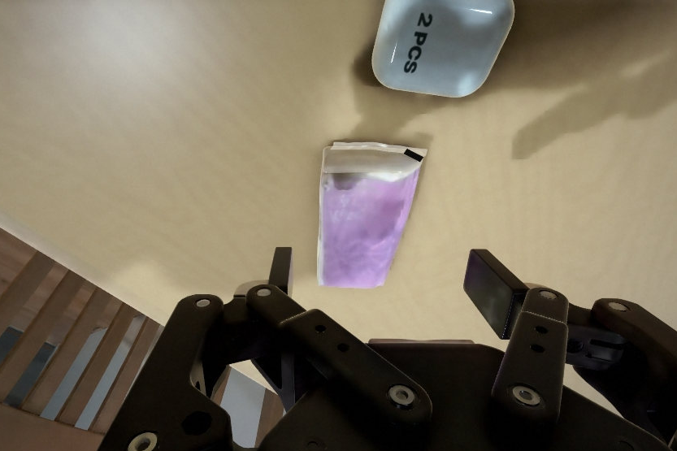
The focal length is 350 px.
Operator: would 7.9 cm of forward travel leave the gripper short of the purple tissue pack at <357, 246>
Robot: no
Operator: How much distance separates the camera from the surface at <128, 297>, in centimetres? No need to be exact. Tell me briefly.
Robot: Roughly 31 cm.
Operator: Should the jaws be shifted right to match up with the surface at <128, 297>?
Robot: no
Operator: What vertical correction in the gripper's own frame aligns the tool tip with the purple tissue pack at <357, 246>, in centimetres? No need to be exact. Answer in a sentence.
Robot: The TCP, moving up or down in the end effector's frame to center on the purple tissue pack at <357, 246>, needs to go 2 cm down.
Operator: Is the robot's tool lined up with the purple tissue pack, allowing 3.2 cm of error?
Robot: yes
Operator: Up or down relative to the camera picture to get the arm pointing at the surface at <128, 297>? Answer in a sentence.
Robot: Go down to aim at the surface at <128, 297>.
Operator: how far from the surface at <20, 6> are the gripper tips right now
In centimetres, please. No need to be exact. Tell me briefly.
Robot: About 19 cm.
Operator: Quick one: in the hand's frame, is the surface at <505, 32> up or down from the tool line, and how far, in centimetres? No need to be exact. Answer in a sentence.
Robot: The up/down move of the end effector in its own frame that lines it up with the surface at <505, 32> is 10 cm up.
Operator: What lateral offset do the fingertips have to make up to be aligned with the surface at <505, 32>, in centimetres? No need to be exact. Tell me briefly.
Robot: Roughly 5 cm to the right for the surface at <505, 32>.
